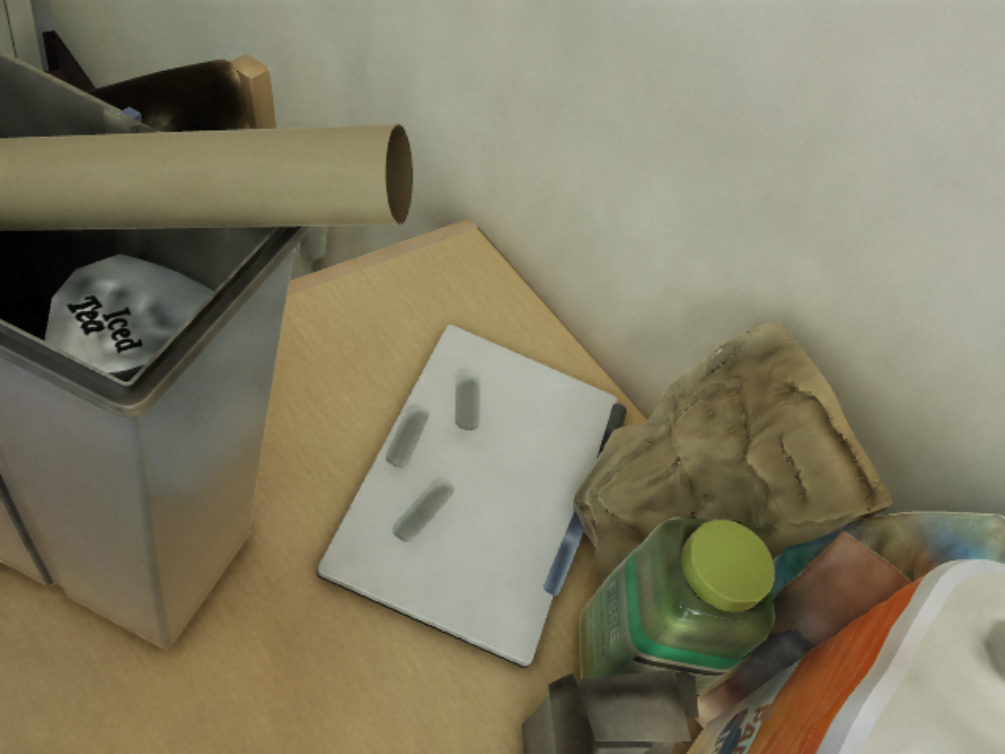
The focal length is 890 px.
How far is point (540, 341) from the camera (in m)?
0.932
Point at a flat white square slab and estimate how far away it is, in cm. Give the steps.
Location: (449, 481)
Edges: (381, 449), (581, 537)
Apparent size = sqrt((581 - 381)^2 + (537 - 449)^2) = 219 px
Physical size ≈ 19.3 cm
Depth = focal length * physical size / apparent size = 890 * 19.3 / 219 = 78.4 cm
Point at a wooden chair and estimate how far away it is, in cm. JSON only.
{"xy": [261, 76], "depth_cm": 91.9}
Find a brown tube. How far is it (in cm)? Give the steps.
Location: (182, 183)
Edges: (204, 130), (207, 227)
Apparent size = sqrt((207 - 204)^2 + (227 - 130)^2) = 97 px
Physical size ≈ 4.6 cm
Depth = focal length * physical size / apparent size = 890 * 4.6 / 97 = 42.2 cm
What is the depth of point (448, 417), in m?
0.831
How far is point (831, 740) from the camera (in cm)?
43.5
